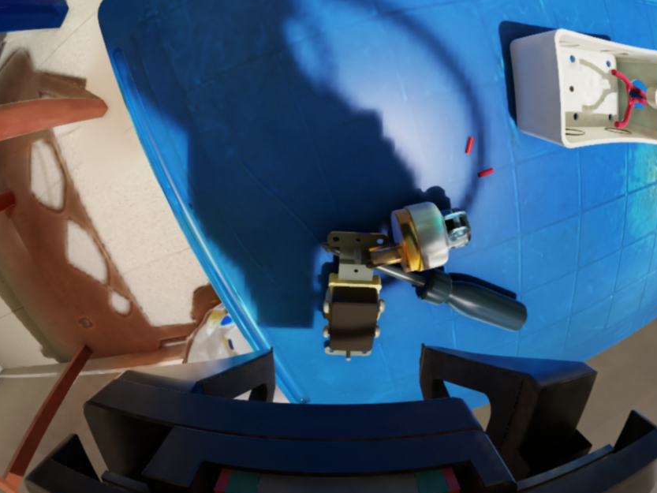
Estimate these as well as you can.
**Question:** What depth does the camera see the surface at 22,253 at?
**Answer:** The surface at 22,253 sits about 31.4 in away.

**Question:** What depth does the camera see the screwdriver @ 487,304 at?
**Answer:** The screwdriver @ 487,304 sits about 7.3 in away.

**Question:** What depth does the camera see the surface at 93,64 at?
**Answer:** The surface at 93,64 sits about 20.7 in away.

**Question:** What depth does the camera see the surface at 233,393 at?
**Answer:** The surface at 233,393 sits about 2.8 in away.

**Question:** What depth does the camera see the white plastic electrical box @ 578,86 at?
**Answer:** The white plastic electrical box @ 578,86 sits about 5.4 in away.

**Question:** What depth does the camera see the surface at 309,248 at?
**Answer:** The surface at 309,248 sits about 7.6 in away.

